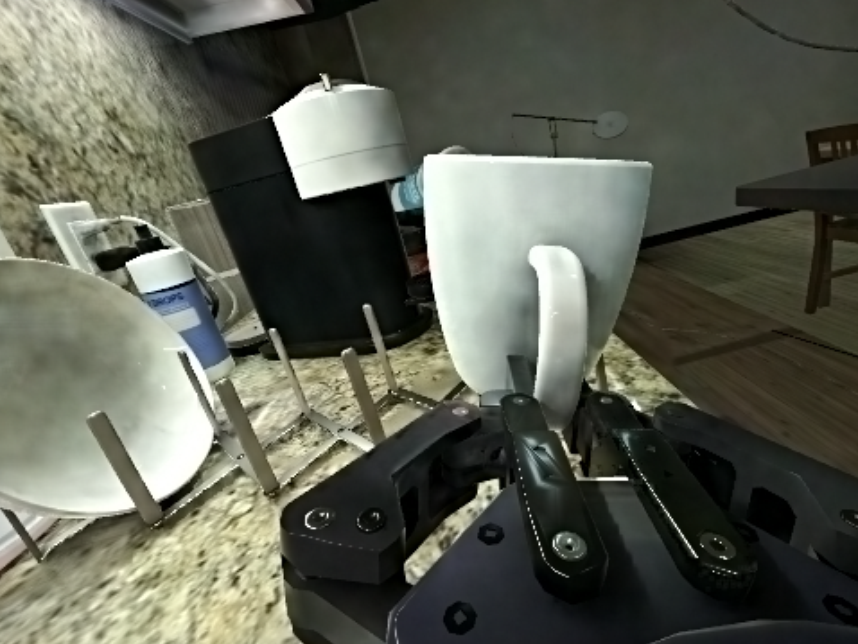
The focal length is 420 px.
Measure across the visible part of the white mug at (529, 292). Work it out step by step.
Actual size: about 7.9 cm
Edge pixels: (432, 289), (624, 296)
Size in the image = sqrt((624 - 432)^2 + (296 - 289)^2) = 192 px
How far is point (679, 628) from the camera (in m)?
0.063
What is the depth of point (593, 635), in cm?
6.2
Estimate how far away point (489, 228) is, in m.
0.148
